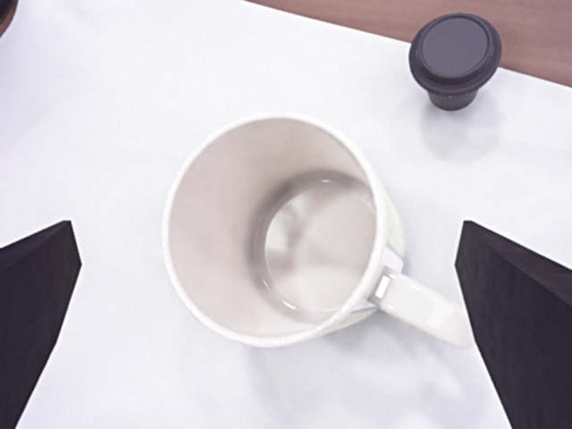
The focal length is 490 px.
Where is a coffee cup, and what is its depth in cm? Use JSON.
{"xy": [256, 243], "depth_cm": 24.4}
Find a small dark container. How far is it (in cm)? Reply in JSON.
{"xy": [450, 101], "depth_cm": 22.3}
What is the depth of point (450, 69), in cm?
20.0
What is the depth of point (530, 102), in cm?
22.7
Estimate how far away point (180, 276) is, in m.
0.17
